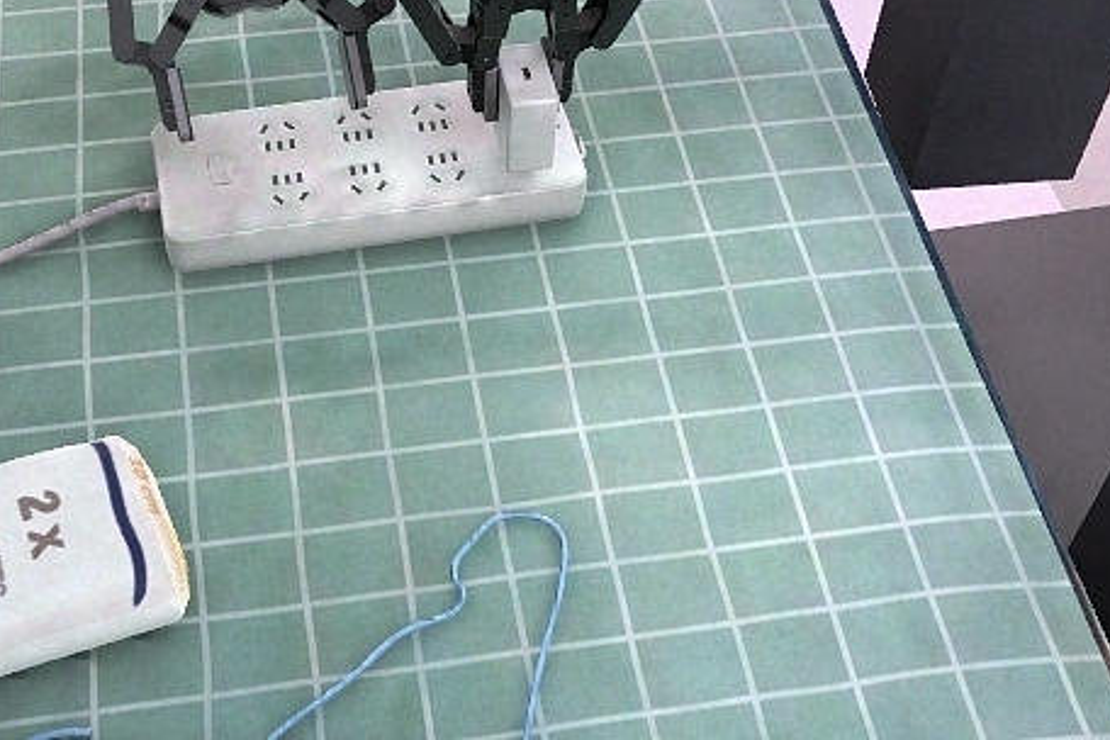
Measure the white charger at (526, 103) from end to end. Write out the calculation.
Real size ≈ 6.6 cm
Edges: (521, 172), (531, 44)
Size in the image = √((531 − 521)² + (172 − 44)²) = 128 px
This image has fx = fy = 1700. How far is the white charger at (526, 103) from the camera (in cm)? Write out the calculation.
Depth = focal length × real size / size in the image = 1700 × 6.6 / 128 = 87.7 cm
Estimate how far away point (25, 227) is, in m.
0.91
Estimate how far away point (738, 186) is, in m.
0.94
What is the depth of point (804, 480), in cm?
81.7
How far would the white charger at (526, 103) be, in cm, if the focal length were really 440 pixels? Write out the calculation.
Depth = focal length × real size / size in the image = 440 × 6.6 / 128 = 22.7 cm
